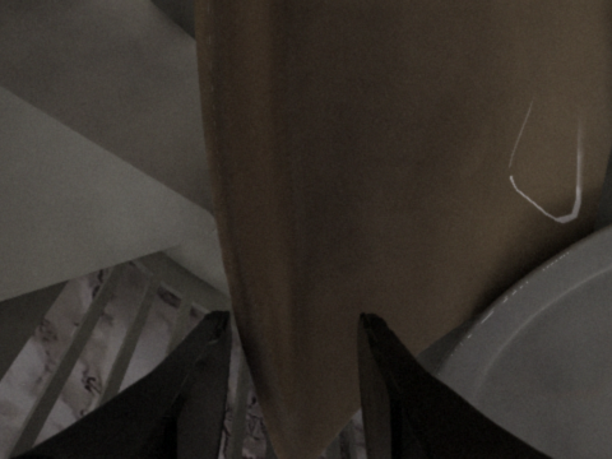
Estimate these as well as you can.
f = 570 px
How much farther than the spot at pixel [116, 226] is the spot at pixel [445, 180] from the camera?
Approx. 86mm.
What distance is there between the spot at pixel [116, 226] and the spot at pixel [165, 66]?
Approx. 62mm.
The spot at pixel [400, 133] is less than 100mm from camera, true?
No.
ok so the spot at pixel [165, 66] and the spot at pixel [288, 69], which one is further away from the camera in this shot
The spot at pixel [165, 66].
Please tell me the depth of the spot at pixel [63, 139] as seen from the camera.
Approx. 103mm.
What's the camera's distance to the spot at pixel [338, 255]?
Approx. 182mm.
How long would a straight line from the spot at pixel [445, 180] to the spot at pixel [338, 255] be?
Approx. 49mm.
